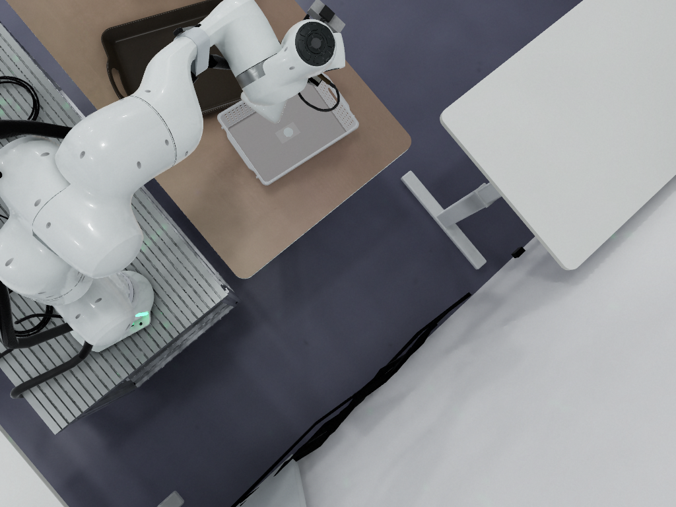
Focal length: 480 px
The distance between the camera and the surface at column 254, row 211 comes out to one hundred twenty-three centimetres.
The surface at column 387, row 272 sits two hundred fifteen centimetres from the camera.
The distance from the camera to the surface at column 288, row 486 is one hundred sixty-six centimetres.
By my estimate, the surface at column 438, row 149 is two hundred twenty-seven centimetres from the camera.
